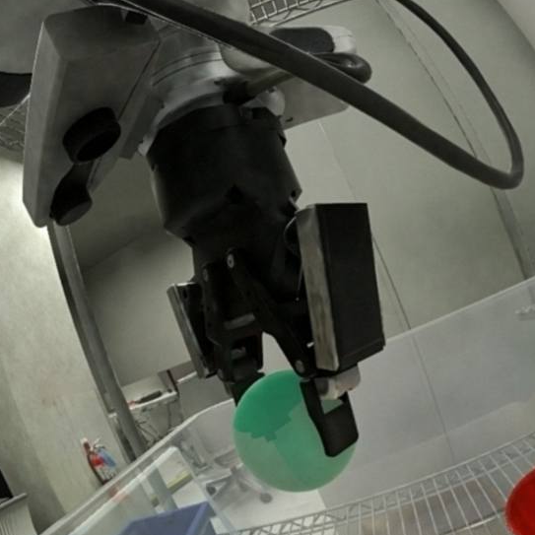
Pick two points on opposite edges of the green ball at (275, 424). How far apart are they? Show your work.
Actual size: about 6.1 cm
Opposite edges: (246, 390), (327, 484)
Size in pixels = sqrt((327 - 246)^2 + (484 - 390)^2) = 124 px
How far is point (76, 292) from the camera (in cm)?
56.9
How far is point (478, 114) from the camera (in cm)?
100.5
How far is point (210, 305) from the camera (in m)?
0.19
